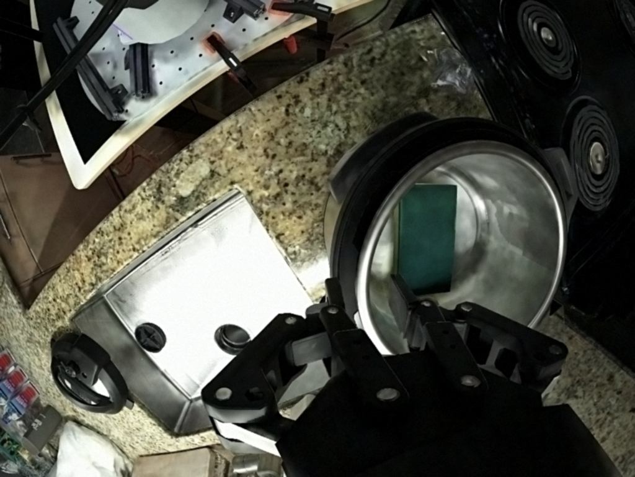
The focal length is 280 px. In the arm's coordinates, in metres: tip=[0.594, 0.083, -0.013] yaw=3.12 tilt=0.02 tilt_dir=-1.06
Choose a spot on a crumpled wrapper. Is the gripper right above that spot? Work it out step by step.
Crumpled wrapper: pixel (456, 74)
Where the gripper would land: (357, 279)
Gap right in the picture: about 0.186 m
Gap up in the picture: about 0.210 m
Picture right, in the arm's axes = (cos(yaw), sin(yaw)) = (cos(3.12), sin(3.12)) = (-1.000, 0.022)
Picture up, in the arm's axes = (-sin(yaw), cos(yaw)) = (-0.022, -1.000)
Move = gap right * picture right + gap up * picture up = 0.186 * (-1.000, 0.022) + 0.210 * (-0.022, -1.000) = (-0.191, -0.206) m
New position = tip + move = (0.594, 0.083) + (-0.191, -0.206) = (0.403, -0.123) m
Length of the move = sqrt((-0.191)^2 + (-0.206)^2) = 0.281 m
Lined up (within 0.02 m)? 0.281 >= 0.02, so no
